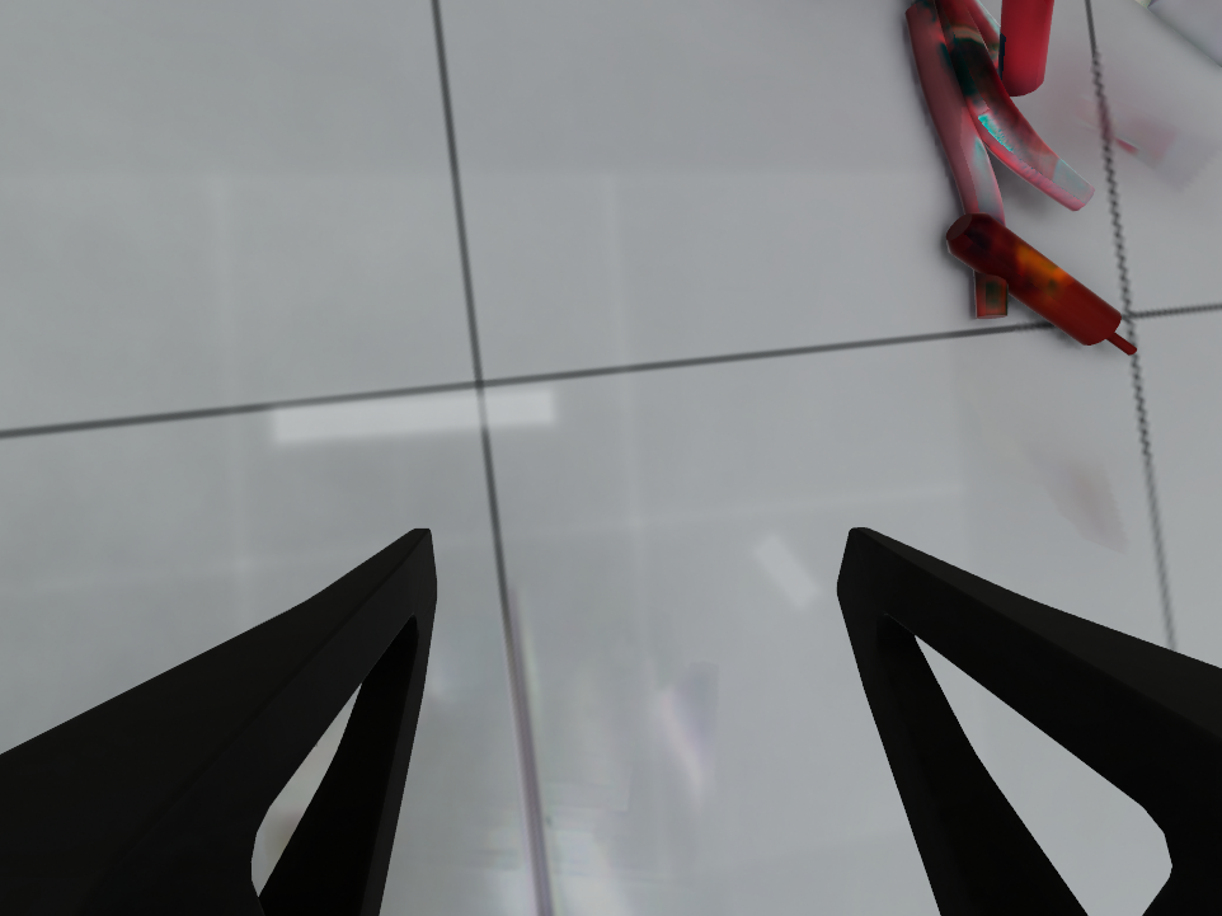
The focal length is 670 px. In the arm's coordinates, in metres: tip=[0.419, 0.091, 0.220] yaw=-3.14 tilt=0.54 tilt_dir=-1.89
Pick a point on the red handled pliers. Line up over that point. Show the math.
Red handled pliers: pixel (935, 34)
Spot straight below the gripper: (508, 480)
Gap right in the image ≈ 0.246 m
Gap up in the image ≈ 0.256 m
Image right, in the arm's axes = (cos(yaw), sin(yaw)) = (cos(-3.14), sin(-3.14)) = (-1.000, -0.002)
Image up, in the arm's axes = (-sin(yaw), cos(yaw)) = (0.002, -1.000)
Move = gap right × image right + gap up × image up = 0.246 × (-1.000, -0.002) + 0.256 × (0.002, -1.000) = (-0.245, -0.256) m
Target = tip + move = (0.419, 0.091) + (-0.245, -0.256) = (0.174, -0.165) m
Length of the move = √((-0.245)² + (-0.256)²) = 0.354 m
Lined up already (within 0.02 m)? 0.354 ≥ 0.02, so no
